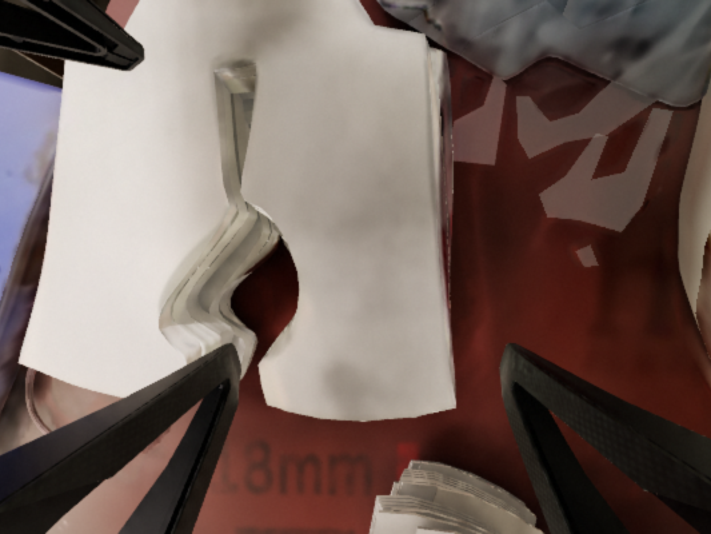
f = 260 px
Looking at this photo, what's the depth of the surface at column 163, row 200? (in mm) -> 136mm
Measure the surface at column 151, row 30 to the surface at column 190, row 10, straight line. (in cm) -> 2.3cm
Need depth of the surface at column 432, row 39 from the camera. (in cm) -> 17.3cm
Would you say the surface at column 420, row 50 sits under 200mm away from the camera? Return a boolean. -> true
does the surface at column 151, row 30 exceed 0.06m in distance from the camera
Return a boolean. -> true
